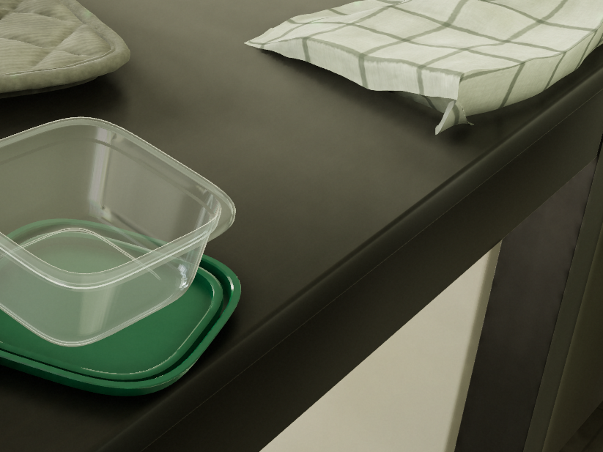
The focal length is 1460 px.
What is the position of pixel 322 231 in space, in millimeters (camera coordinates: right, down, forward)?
(8, 2, 596)

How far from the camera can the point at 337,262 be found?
1.890 feet

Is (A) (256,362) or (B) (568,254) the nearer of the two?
(A) (256,362)

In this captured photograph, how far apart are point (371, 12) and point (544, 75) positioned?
0.103 m

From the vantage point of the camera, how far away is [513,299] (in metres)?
0.977

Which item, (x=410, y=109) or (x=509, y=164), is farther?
(x=509, y=164)

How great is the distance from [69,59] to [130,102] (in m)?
0.034

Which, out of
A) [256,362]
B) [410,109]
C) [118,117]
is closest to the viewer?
[256,362]

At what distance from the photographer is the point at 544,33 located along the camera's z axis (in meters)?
0.759

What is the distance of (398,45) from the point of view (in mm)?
727

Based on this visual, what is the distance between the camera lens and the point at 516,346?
0.991 meters

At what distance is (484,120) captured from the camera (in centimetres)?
70.8

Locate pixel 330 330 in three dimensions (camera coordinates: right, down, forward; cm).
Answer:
(1.3, 4.6, 63.5)

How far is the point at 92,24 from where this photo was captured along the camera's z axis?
2.341 ft

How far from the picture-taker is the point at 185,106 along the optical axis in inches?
26.75

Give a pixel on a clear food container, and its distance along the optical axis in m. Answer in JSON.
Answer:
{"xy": [116, 247], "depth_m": 0.550}

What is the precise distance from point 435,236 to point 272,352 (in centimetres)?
14.6

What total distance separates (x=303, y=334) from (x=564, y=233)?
1.213 ft
